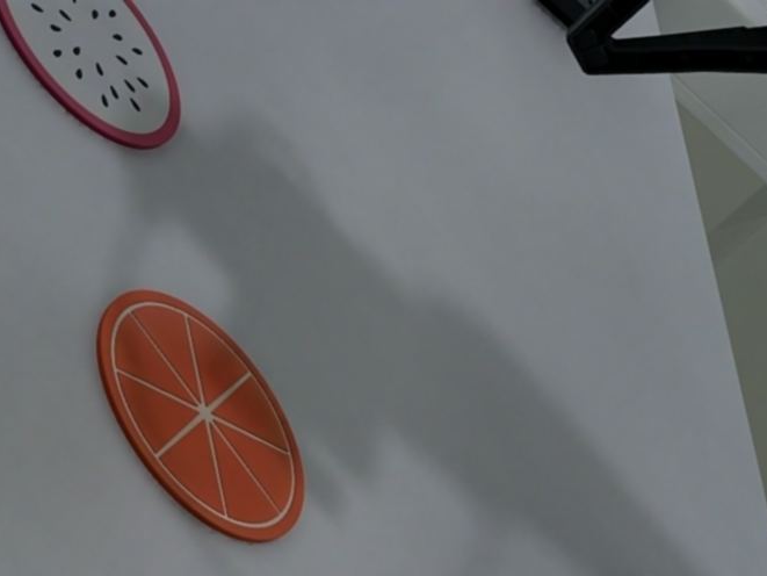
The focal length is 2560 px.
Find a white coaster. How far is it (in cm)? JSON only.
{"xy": [89, 36], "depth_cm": 95.8}
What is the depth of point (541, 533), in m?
1.027
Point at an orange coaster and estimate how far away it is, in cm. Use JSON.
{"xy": [245, 453], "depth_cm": 88.2}
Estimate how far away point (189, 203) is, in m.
0.953
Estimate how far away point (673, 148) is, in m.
1.393
